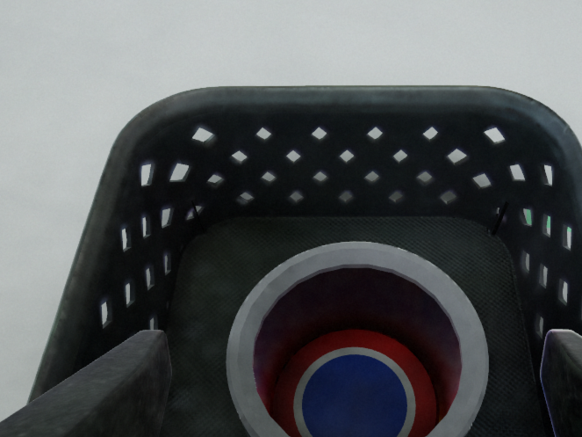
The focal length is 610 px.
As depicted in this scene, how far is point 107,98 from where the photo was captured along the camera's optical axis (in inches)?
11.38

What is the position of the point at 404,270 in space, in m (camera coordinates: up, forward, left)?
(-0.011, 0.131, -0.025)

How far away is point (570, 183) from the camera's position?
0.550 feet

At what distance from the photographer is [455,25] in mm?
307

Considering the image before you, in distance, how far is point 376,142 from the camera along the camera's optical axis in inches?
7.99

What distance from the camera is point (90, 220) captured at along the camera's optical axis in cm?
16.6

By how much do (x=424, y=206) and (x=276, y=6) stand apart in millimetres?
158

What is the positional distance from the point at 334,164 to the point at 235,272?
0.171 feet

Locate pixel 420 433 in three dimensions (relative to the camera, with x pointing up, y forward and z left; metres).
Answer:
(-0.049, 0.137, -0.030)

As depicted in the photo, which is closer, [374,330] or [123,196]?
[374,330]

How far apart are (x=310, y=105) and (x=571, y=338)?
4.68 inches

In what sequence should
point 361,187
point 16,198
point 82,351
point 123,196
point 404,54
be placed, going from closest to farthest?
point 82,351 < point 123,196 < point 361,187 < point 16,198 < point 404,54

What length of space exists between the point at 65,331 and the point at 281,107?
0.093 metres

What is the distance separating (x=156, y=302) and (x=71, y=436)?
123mm

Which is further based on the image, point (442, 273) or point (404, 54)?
point (404, 54)

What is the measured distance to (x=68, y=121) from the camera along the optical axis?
28.1 centimetres

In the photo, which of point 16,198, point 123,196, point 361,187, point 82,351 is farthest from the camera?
point 16,198

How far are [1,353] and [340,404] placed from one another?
12.9 cm

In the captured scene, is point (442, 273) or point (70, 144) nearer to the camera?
point (442, 273)

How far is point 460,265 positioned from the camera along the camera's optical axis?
0.705ft

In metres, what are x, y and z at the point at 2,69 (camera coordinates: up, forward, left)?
(0.071, 0.307, 0.137)

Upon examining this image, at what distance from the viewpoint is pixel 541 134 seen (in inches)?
7.14

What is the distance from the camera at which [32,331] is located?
217mm
